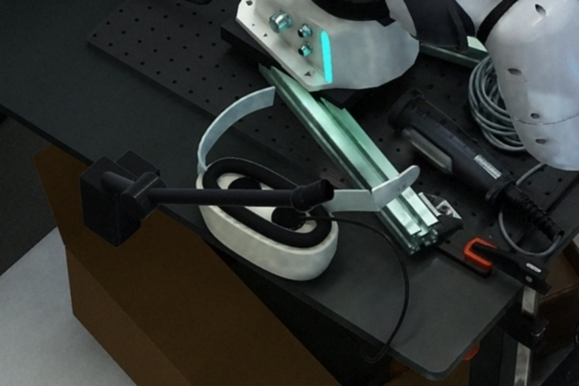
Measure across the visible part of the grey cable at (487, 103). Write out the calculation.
Real size ~ 10.9 cm
Edges: (474, 68), (506, 150)
Size in the image = sqrt((506 - 474)**2 + (150 - 68)**2) = 88 px
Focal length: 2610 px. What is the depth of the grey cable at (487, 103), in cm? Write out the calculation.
Distance from the camera = focal length * real size / size in the image = 2610 * 10.9 / 88 = 323.3 cm
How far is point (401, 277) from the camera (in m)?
2.976
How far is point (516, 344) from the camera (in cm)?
330.8
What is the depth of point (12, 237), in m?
3.923
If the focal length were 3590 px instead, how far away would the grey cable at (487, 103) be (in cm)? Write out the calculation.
Distance from the camera = focal length * real size / size in the image = 3590 * 10.9 / 88 = 444.7 cm
